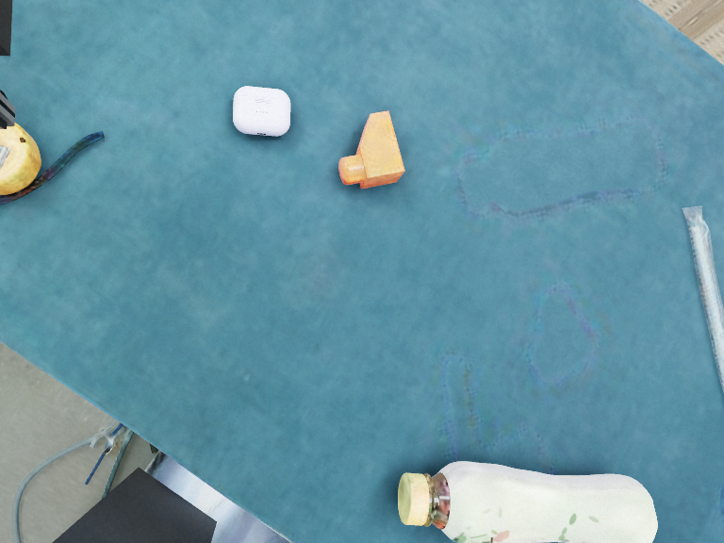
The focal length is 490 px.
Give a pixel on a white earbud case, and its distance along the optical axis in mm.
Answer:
(268, 121), 454 mm

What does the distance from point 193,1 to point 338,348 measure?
0.373 metres

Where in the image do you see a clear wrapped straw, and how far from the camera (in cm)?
(705,261), 53.4 cm

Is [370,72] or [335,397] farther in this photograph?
[370,72]

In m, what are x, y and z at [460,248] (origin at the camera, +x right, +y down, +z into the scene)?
(0.099, -0.023, 0.493)

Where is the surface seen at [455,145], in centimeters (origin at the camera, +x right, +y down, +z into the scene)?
(9.8, -13.2, 51.2)

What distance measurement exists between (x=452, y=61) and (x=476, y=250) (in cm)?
20.9

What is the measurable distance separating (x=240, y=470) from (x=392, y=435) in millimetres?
138

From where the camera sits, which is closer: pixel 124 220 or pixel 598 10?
pixel 124 220

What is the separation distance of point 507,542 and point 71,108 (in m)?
0.539

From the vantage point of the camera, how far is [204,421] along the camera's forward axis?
419mm

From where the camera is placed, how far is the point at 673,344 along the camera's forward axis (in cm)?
52.2

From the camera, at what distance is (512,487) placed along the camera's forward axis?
403 millimetres

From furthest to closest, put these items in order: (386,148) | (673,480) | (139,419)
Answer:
(673,480) > (386,148) > (139,419)

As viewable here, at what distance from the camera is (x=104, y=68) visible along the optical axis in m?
0.454

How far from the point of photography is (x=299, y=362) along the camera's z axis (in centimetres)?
44.3

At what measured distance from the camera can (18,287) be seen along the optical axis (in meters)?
0.408

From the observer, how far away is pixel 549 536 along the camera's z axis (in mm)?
406

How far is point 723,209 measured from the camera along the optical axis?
0.565 m

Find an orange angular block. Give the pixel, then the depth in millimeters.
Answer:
(371, 156), 458 millimeters
